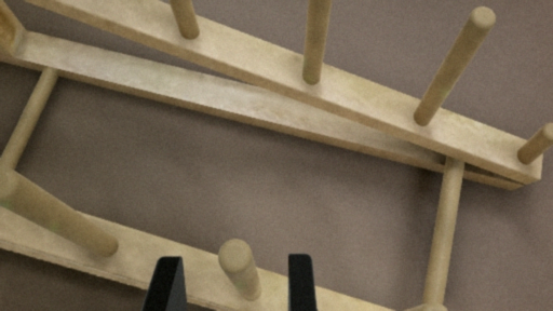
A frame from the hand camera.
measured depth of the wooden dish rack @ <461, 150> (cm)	24.0
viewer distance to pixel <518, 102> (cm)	28.5
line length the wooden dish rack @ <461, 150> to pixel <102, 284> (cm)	18.2
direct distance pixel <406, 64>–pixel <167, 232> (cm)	16.0
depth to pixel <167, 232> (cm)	25.9
